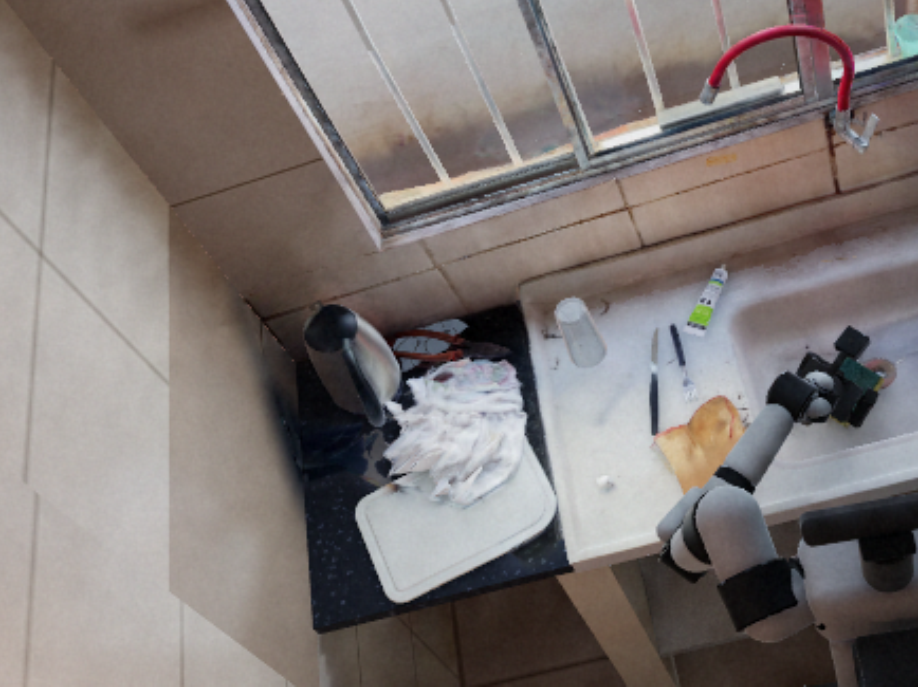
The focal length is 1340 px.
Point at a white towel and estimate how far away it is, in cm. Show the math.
Pixel: (455, 409)
Endpoints: (452, 498), (458, 361)
Size in the image = sqrt((458 - 452)**2 + (498 - 361)**2) = 137 px
Physical size ~ 24.7 cm
Distance = focal length * physical size / size in the image = 1340 * 24.7 / 137 = 241.6 cm
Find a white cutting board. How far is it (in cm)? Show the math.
Pixel: (402, 559)
Endpoints: (370, 555), (543, 472)
Size in the image = sqrt((543 - 370)**2 + (555 - 472)**2) = 192 px
Physical size ~ 32.0 cm
Distance = focal length * physical size / size in the image = 1340 * 32.0 / 192 = 223.3 cm
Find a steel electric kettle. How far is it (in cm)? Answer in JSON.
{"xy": [333, 341], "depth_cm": 219.2}
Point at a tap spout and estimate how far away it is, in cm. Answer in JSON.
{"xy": [830, 39], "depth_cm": 193.2}
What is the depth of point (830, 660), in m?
2.810
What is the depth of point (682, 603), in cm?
266.9
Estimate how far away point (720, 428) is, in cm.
217.8
